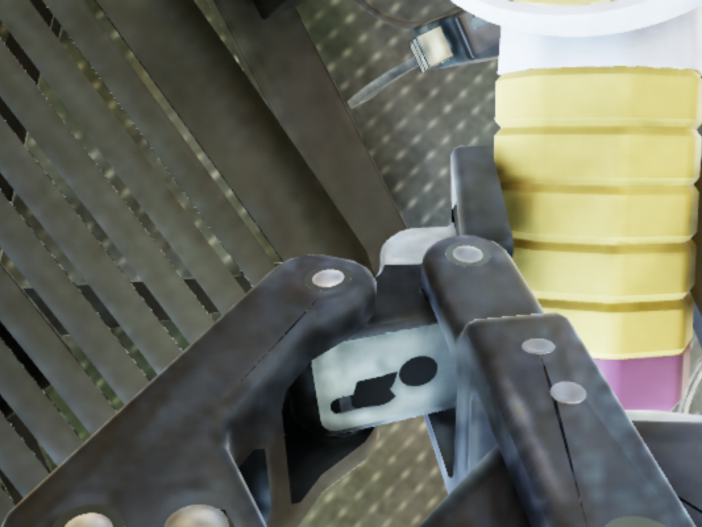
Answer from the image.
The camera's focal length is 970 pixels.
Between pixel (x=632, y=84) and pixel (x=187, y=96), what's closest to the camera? Pixel (x=632, y=84).
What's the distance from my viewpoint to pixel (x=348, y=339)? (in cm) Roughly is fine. 12 cm.
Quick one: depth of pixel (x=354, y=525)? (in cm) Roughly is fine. 105 cm.
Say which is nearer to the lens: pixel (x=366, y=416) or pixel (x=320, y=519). Pixel (x=366, y=416).
